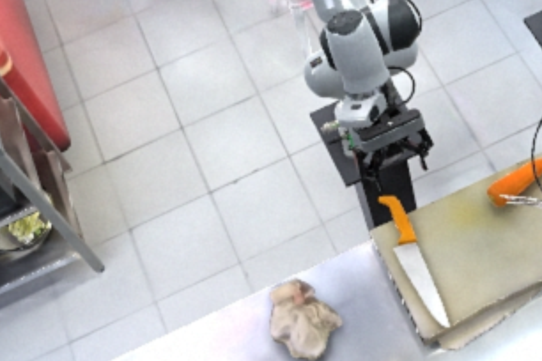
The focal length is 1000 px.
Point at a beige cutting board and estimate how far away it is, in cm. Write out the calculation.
Position in the image: (479, 261)
Edges: (463, 187), (515, 297)
Size in the image = √((515 − 463)² + (297 − 187)²) = 122 px
Real size ≈ 29.3 cm
Distance from the camera = focal length × real size / size in the image = 1000 × 29.3 / 122 = 240.2 cm
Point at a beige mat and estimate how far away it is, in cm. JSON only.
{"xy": [496, 317], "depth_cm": 220.9}
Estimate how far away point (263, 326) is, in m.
2.266
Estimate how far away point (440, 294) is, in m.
2.216
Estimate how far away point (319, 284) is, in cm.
230.3
